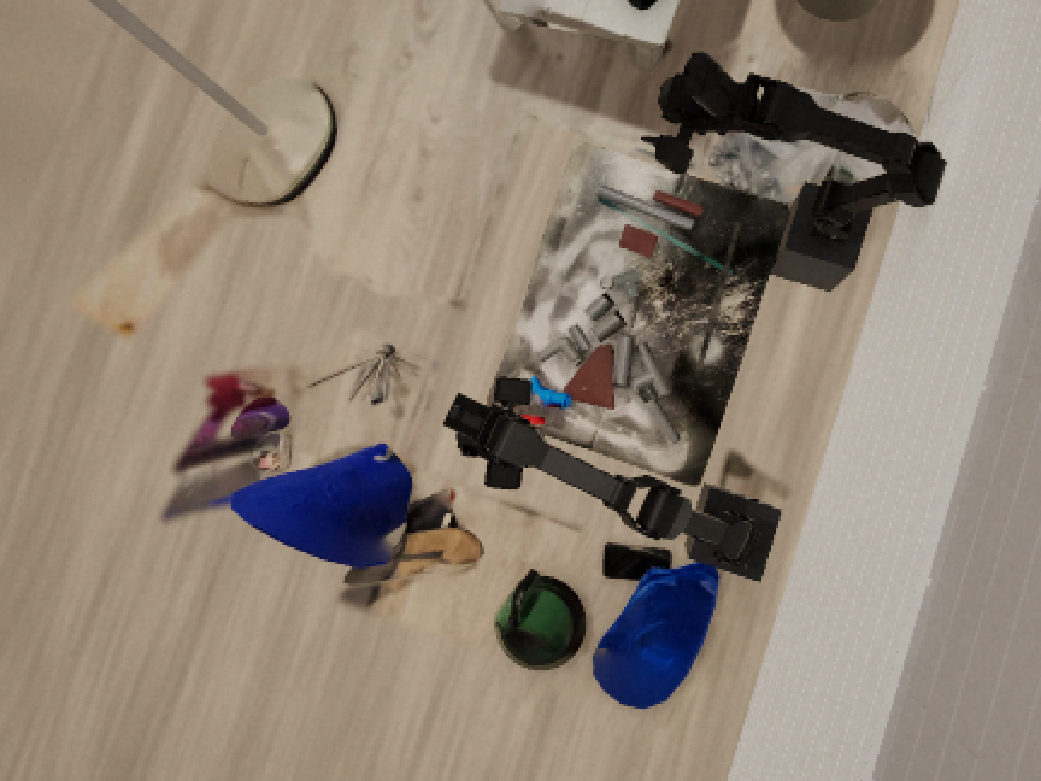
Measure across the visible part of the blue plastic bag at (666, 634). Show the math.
Real span ≈ 17.7 cm
Endpoints: (626, 607), (696, 655)
Apparent span = √((696 − 626)² + (655 − 607)²) = 85 px
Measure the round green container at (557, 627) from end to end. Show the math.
Real span ≈ 19.3 cm
Endpoints: (508, 655), (573, 590)
Apparent span = √((573 − 508)² + (655 − 590)²) = 92 px
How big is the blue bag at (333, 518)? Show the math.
Real span ≈ 33.0 cm
Endpoints: (272, 537), (411, 494)
Apparent span = √((411 − 272)² + (537 − 494)²) = 145 px
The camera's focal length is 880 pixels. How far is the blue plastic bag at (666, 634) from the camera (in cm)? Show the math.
Distance = focal length × real span ÷ apparent span = 880 × 17.7 ÷ 85 = 183.2 cm
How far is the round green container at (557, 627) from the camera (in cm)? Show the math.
Distance = focal length × real span ÷ apparent span = 880 × 19.3 ÷ 92 = 184.6 cm
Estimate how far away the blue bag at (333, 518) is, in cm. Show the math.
Distance = focal length × real span ÷ apparent span = 880 × 33.0 ÷ 145 = 200.3 cm
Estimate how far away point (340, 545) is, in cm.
188.0
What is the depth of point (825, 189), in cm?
156.5
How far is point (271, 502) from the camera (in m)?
1.906
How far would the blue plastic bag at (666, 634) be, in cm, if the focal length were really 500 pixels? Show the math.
Distance = focal length × real span ÷ apparent span = 500 × 17.7 ÷ 85 = 104.1 cm
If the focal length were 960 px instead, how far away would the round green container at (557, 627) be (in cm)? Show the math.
Distance = focal length × real span ÷ apparent span = 960 × 19.3 ÷ 92 = 201.4 cm
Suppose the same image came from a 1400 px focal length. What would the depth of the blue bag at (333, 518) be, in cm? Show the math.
Distance = focal length × real span ÷ apparent span = 1400 × 33.0 ÷ 145 = 318.6 cm
